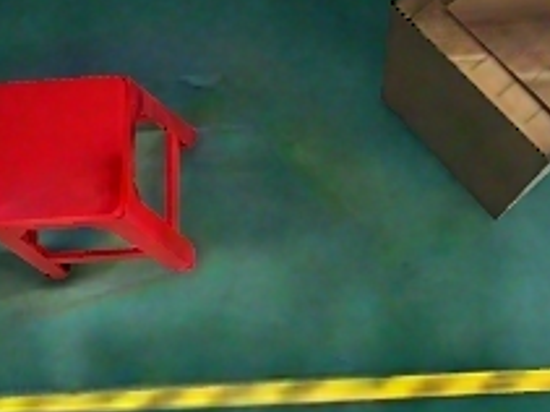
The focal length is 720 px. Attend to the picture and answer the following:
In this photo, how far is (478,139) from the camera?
5.298 ft

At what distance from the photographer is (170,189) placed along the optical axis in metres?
1.854

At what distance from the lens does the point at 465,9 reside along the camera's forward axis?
5.576 feet

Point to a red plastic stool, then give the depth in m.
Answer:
(53, 129), 1.575 m

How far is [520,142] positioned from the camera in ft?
4.684
